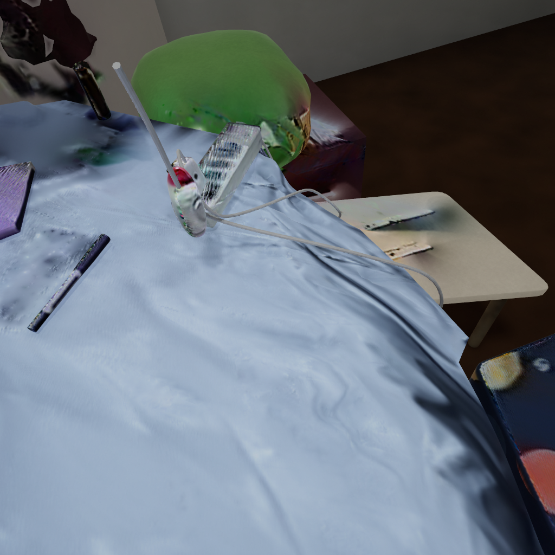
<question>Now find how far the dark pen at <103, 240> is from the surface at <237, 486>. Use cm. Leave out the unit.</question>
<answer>31.8</answer>
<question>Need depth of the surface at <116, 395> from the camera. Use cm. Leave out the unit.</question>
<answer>36.7</answer>
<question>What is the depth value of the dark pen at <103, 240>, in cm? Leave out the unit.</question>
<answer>48.0</answer>
